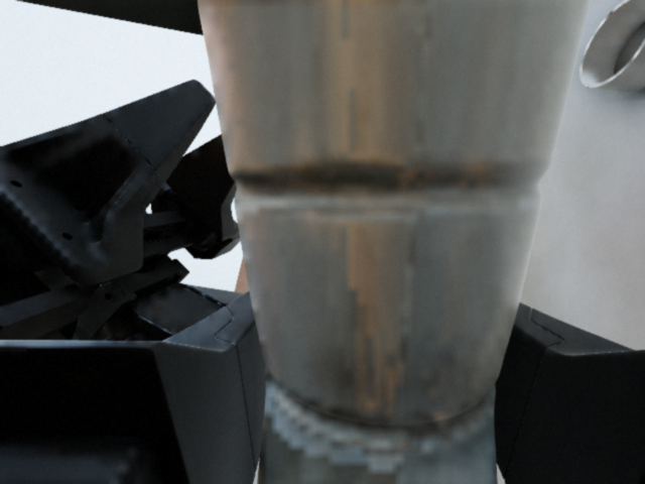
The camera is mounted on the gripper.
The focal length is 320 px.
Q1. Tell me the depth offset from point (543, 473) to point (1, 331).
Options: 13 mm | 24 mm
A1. 24 mm

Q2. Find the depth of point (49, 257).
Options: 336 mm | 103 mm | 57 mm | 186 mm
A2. 103 mm

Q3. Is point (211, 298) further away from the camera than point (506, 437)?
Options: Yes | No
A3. Yes

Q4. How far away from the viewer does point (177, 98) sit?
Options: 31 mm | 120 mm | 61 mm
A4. 120 mm

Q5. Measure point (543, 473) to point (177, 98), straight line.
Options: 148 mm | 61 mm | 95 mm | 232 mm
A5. 148 mm

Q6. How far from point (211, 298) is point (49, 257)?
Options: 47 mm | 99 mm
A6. 99 mm

